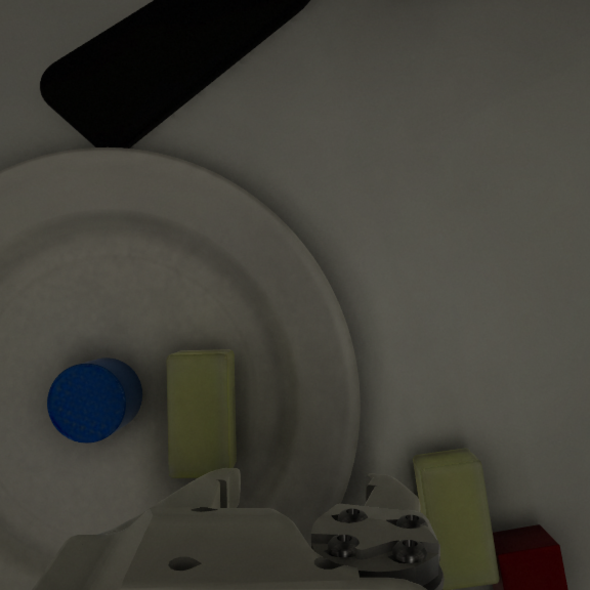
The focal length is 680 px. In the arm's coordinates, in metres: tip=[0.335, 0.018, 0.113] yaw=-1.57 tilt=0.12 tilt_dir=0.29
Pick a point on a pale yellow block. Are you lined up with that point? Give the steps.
Pale yellow block: at (212, 447)
Where the gripper would land: (295, 449)
Offset right in the image ~ -0.026 m
Offset up in the image ~ 0.004 m
Image right, in the arm's axes = (cos(yaw), sin(yaw)) = (cos(-1.57), sin(-1.57)) = (0.001, -1.000)
Image up, in the arm's axes = (-sin(yaw), cos(yaw)) = (1.000, 0.001)
Move = offset right * image right + offset up * image up = -0.026 * (0.001, -1.000) + 0.004 * (1.000, 0.001) = (0.004, 0.026) m
Goal = tip + move = (0.335, 0.018) + (0.004, 0.026) = (0.339, 0.044) m
Length of the move = sqrt(0.004**2 + 0.026**2) = 0.026 m
Lined up (within 0.02 m)? 0.026 >= 0.02, so no
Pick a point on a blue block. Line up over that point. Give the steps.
Blue block: at (73, 398)
Where the gripper would land: (295, 449)
Offset right in the image ~ -0.070 m
Offset up in the image ~ 0.019 m
Image right, in the arm's axes = (cos(yaw), sin(yaw)) = (cos(-1.57), sin(-1.57)) = (0.001, -1.000)
Image up, in the arm's axes = (-sin(yaw), cos(yaw)) = (1.000, 0.001)
Move = offset right * image right + offset up * image up = -0.070 * (0.001, -1.000) + 0.019 * (1.000, 0.001) = (0.019, 0.070) m
Goal = tip + move = (0.335, 0.018) + (0.019, 0.070) = (0.354, 0.088) m
Length of the move = sqrt(0.019**2 + 0.070**2) = 0.073 m
Lined up before the move (within 0.02 m)? 0.073 >= 0.02, so no
